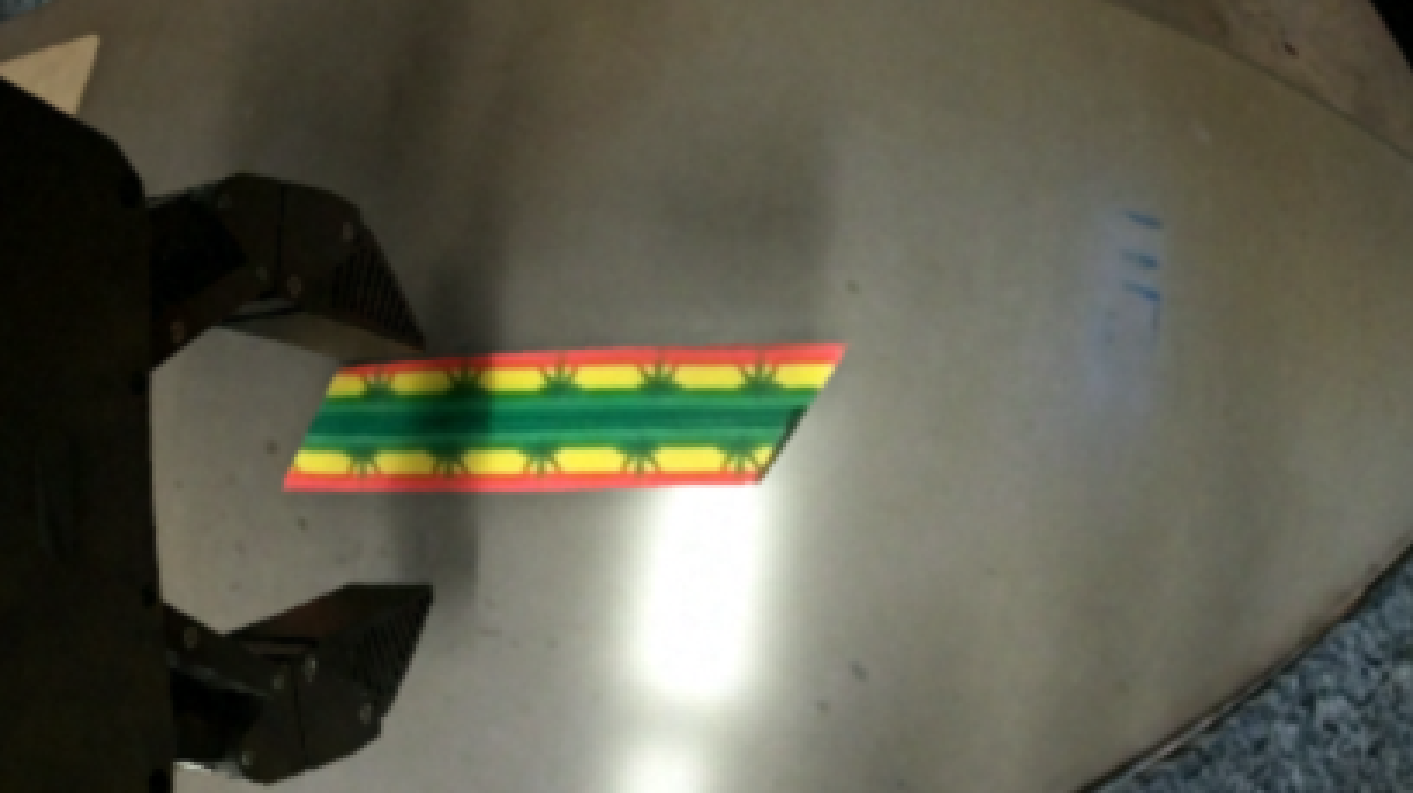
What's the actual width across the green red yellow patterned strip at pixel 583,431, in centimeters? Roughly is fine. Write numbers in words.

five centimetres

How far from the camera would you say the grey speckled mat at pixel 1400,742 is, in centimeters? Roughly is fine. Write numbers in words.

nineteen centimetres

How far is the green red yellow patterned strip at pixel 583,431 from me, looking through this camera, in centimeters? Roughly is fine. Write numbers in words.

twenty-four centimetres

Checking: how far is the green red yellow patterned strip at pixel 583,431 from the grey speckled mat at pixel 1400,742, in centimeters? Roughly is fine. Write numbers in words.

thirty-eight centimetres

